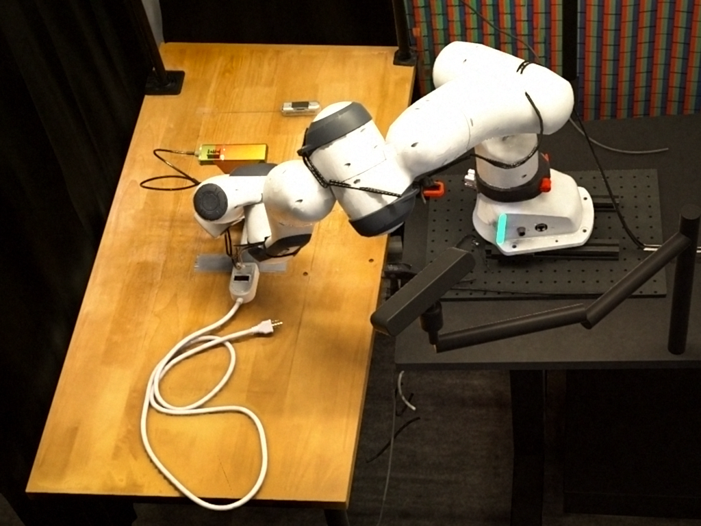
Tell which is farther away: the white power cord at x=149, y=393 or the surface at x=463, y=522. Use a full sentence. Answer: Ranking the white power cord at x=149, y=393 and the surface at x=463, y=522 by depth, the farther comes out as the surface at x=463, y=522.
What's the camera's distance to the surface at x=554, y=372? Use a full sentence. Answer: The surface at x=554, y=372 sits 3.38 m from the camera.
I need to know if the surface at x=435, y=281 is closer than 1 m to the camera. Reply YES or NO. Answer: NO.
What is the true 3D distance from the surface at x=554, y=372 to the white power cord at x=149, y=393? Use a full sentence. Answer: The estimated distance from the white power cord at x=149, y=393 to the surface at x=554, y=372 is 1.21 m.
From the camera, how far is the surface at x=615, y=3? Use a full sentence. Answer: The depth of the surface at x=615, y=3 is 3.04 m.
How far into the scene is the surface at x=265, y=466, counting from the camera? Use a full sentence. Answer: The scene depth at the surface at x=265, y=466 is 2.41 m.
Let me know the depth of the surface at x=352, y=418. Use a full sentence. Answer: From where the picture was taken, the surface at x=352, y=418 is about 2.46 m away.
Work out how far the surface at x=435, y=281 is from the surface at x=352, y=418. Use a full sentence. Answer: The surface at x=435, y=281 and the surface at x=352, y=418 sit about 0.59 m from each other.
